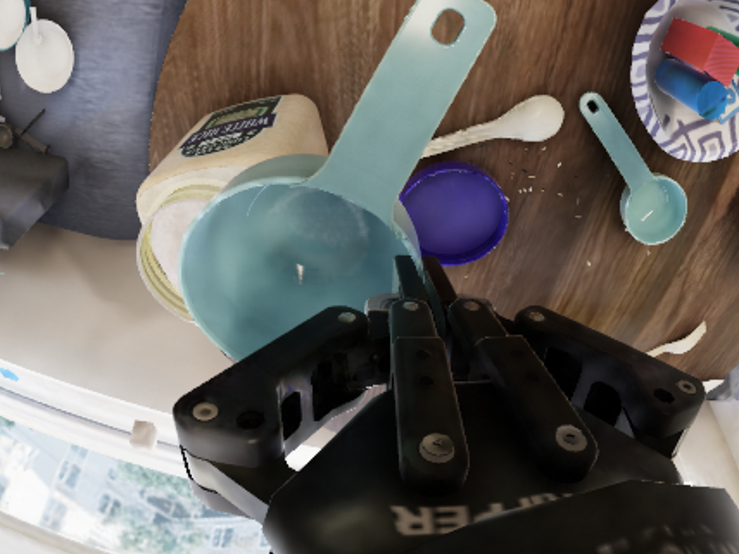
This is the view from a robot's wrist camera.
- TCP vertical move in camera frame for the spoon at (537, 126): up
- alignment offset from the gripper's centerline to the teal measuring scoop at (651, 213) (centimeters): 25 to the right; 2 down
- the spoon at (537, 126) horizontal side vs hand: right
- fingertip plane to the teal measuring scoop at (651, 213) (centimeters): 18
